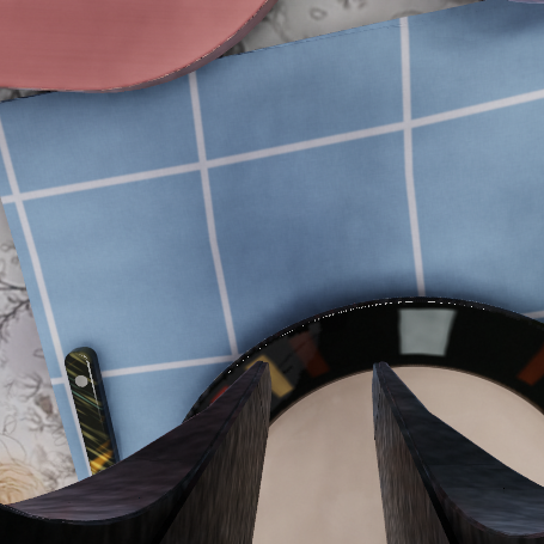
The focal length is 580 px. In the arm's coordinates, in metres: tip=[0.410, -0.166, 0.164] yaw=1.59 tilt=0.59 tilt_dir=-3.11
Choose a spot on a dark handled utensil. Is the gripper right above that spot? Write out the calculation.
Dark handled utensil: at (85, 365)
Spot straight below the gripper: (327, 259)
Gap right in the picture ≈ -0.103 m
Gap up in the picture ≈ -0.044 m
Picture right, in the arm's axes = (cos(yaw), sin(yaw)) = (cos(1.59), sin(1.59)) = (-0.019, 1.000)
Picture up, in the arm's axes = (-sin(yaw), cos(yaw)) = (-1.000, -0.019)
Move = gap right · picture right + gap up · picture up = -0.103 · (-0.019, 1.000) + (-0.044) · (-1.000, -0.019) = (0.046, -0.102) m
Goal = tip + move = (0.410, -0.166) + (0.046, -0.102) = (0.456, -0.268) m
Length of the move = √(0.046² + (-0.102)²) = 0.112 m
Lined up (within 0.02 m)? 0.112 ≥ 0.02, so no
